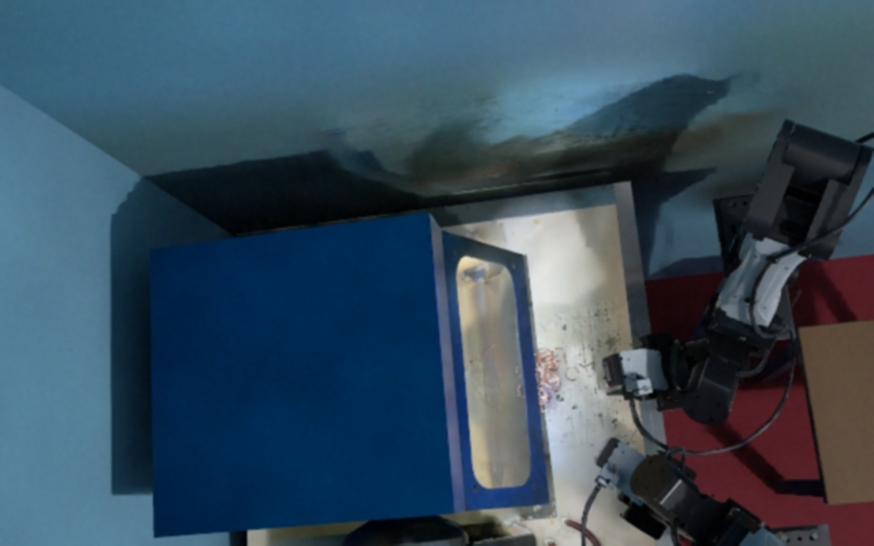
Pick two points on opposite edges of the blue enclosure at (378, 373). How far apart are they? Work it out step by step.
True size ≈ 47.7 cm
Endpoints: (151, 392), (536, 361)
Size in the image = √((536 − 151)² + (392 − 361)²) = 386 px
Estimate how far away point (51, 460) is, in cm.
102.0
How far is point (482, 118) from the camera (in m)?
1.209
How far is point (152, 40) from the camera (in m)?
0.943
